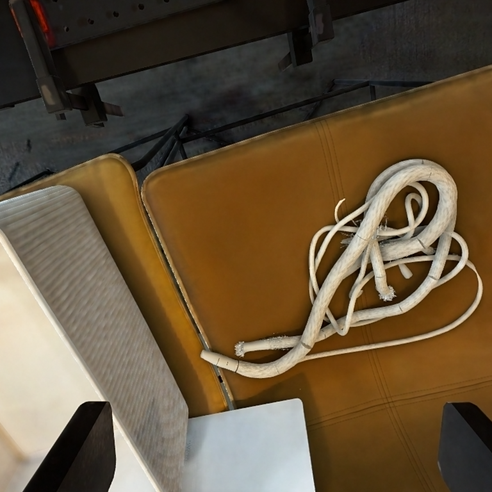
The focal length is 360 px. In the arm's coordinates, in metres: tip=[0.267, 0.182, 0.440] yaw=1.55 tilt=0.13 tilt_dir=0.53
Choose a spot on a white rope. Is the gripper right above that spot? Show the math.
White rope: at (382, 311)
Where the gripper would land: (235, 191)
Error right in the picture ~ 0.197 m
Error up in the picture ~ -0.164 m
Picture right, in the arm's axes = (cos(yaw), sin(yaw)) = (cos(1.55), sin(1.55)) = (0.021, 1.000)
Picture up, in the arm's axes = (-sin(yaw), cos(yaw)) = (-1.000, 0.021)
Move = error right * picture right + error up * picture up = 0.197 * (0.021, 1.000) + (-0.164) * (-1.000, 0.021) = (0.168, 0.194) m
Target = tip + move = (0.267, 0.182) + (0.168, 0.194) = (0.435, 0.376) m
Length of the move = sqrt(0.168**2 + 0.194**2) = 0.257 m
Lined up (within 0.02 m)? 0.257 >= 0.02, so no
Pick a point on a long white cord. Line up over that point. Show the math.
Long white cord: at (463, 261)
Where the gripper would land: (235, 191)
Error right in the picture ~ 0.286 m
Error up in the picture ~ -0.087 m
Picture right, in the arm's axes = (cos(yaw), sin(yaw)) = (cos(1.55), sin(1.55)) = (0.021, 1.000)
Picture up, in the arm's axes = (-sin(yaw), cos(yaw)) = (-1.000, 0.021)
Move = error right * picture right + error up * picture up = 0.286 * (0.021, 1.000) + (-0.087) * (-1.000, 0.021) = (0.093, 0.284) m
Target = tip + move = (0.267, 0.182) + (0.093, 0.284) = (0.360, 0.466) m
Length of the move = sqrt(0.093**2 + 0.284**2) = 0.299 m
Lined up before the move (within 0.02 m)? 0.299 >= 0.02, so no
